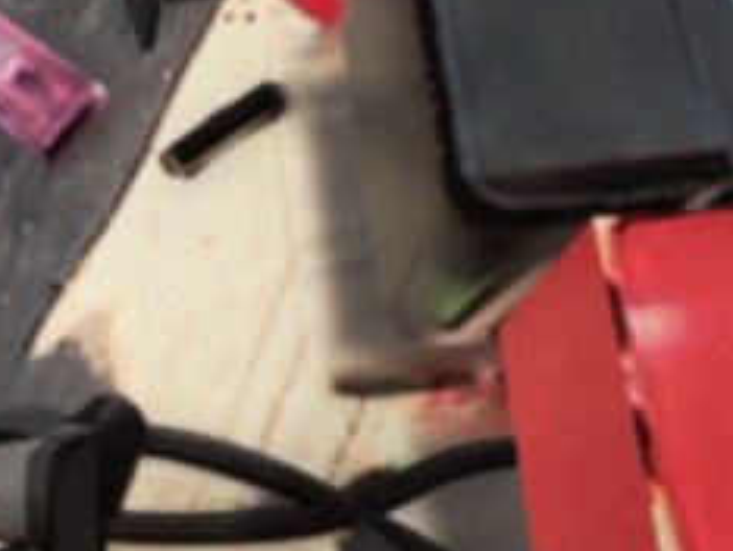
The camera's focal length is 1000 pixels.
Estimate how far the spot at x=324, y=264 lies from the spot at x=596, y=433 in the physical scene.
0.100 m
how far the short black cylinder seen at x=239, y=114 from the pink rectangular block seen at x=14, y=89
0.052 m
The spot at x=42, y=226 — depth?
0.223 m
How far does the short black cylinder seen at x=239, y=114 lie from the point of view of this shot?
0.234 m
